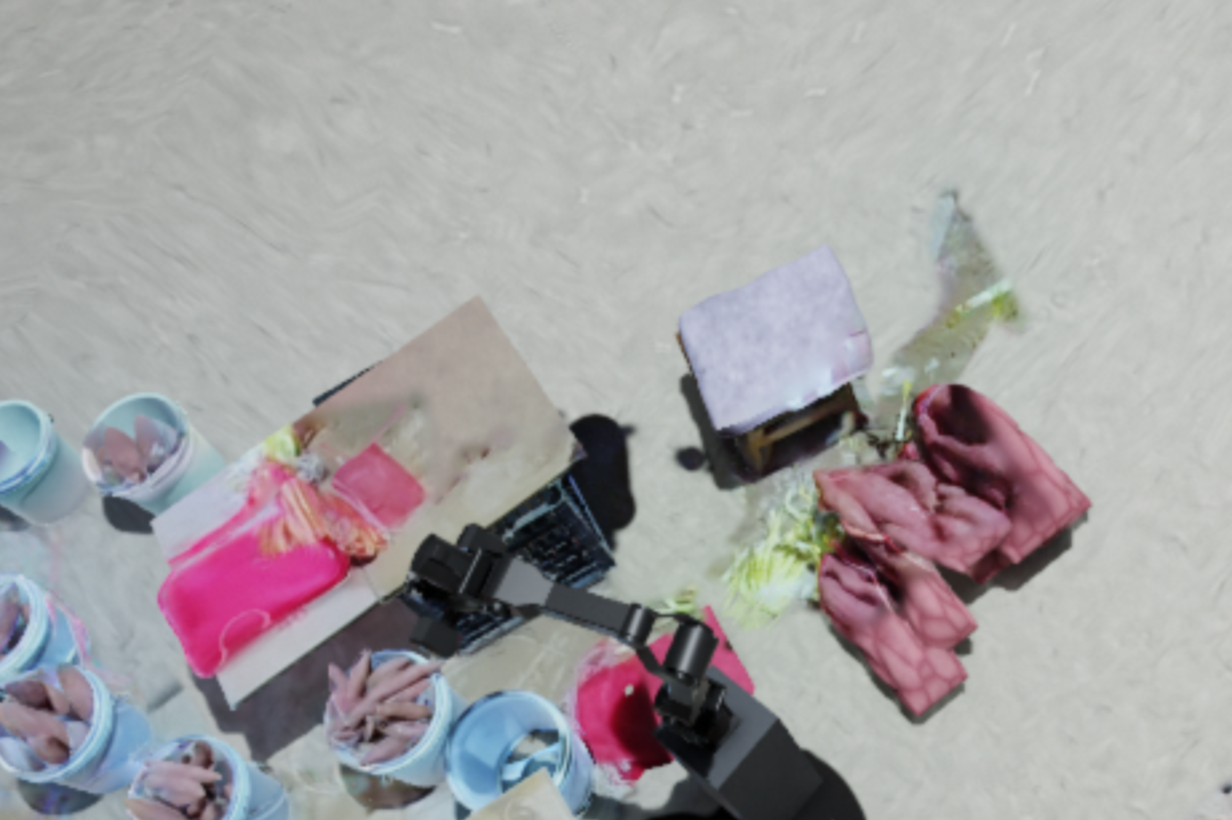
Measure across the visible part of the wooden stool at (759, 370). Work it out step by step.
Actual size: about 31.7 cm
Endpoints: (700, 397), (865, 323)
Size in pixels = sqrt((865 - 700)^2 + (397 - 323)^2) = 181 px
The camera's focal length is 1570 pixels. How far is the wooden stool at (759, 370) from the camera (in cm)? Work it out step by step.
Depth = focal length * actual size / size in pixels = 1570 * 31.7 / 181 = 275.0 cm
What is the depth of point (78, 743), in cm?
283.9
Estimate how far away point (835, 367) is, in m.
2.723
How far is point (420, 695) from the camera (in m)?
2.728
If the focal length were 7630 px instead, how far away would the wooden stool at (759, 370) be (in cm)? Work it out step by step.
Depth = focal length * actual size / size in pixels = 7630 * 31.7 / 181 = 1336.3 cm
